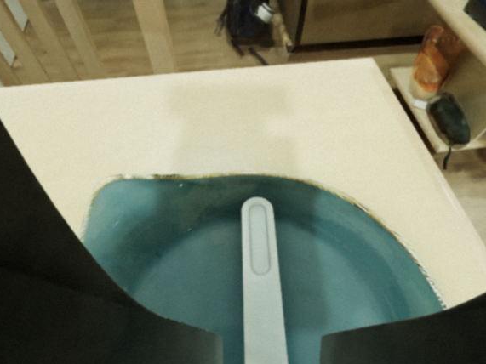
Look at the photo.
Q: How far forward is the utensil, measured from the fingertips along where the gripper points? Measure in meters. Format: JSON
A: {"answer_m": 0.047}
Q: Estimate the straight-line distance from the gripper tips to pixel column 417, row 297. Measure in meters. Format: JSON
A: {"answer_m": 0.088}
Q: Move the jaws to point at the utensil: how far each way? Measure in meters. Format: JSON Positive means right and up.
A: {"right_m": -0.004, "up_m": 0.000}
